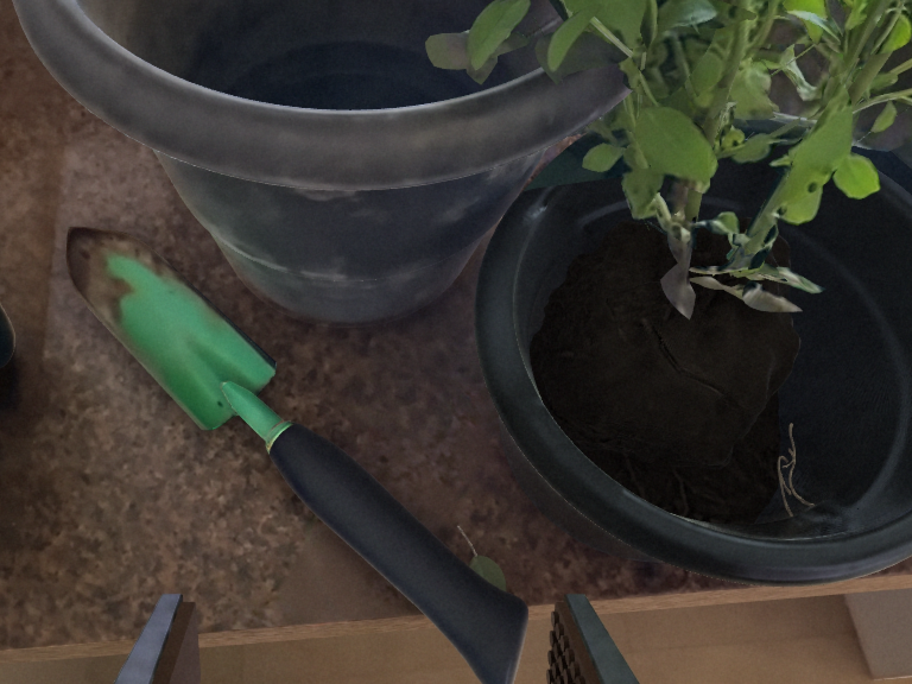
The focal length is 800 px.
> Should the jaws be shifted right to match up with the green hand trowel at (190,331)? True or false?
False
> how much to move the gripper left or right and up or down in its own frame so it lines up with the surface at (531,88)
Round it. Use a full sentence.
To line the gripper up with the surface at (531,88) in its own frame, it should move 5 cm right and 12 cm up.
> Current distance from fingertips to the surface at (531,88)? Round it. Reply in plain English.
Straight-line range from the fingertips to the surface at (531,88): 17 cm.
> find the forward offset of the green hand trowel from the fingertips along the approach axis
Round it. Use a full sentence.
Looking down the gripper's axis, the fingertips are behind the green hand trowel by 28 cm.
